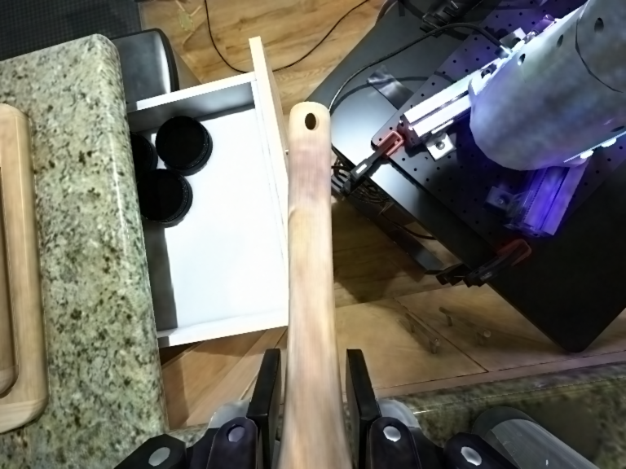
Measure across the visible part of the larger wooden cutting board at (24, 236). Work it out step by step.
Real size ~ 40.7 cm
Opposite edges: (24, 113), (24, 424)
Size in the image = 424 - 113 = 311 px
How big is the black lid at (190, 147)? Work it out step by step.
Real size ~ 10.1 cm
Opposite edges: (160, 127), (207, 159)
Size in the image = sqrt((207 - 160)**2 + (159 - 127)**2) = 57 px
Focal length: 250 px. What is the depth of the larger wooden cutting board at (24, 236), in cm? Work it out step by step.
Depth = focal length * real size / size in the image = 250 * 40.7 / 311 = 32.7 cm
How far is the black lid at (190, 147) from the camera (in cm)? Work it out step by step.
Depth = focal length * real size / size in the image = 250 * 10.1 / 57 = 44.3 cm
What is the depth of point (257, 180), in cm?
45.2
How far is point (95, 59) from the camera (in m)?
0.355
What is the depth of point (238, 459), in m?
0.062
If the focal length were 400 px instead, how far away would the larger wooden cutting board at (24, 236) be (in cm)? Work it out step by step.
Depth = focal length * real size / size in the image = 400 * 40.7 / 311 = 52.3 cm
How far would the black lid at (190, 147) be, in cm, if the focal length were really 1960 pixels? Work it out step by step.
Depth = focal length * real size / size in the image = 1960 * 10.1 / 57 = 347.3 cm
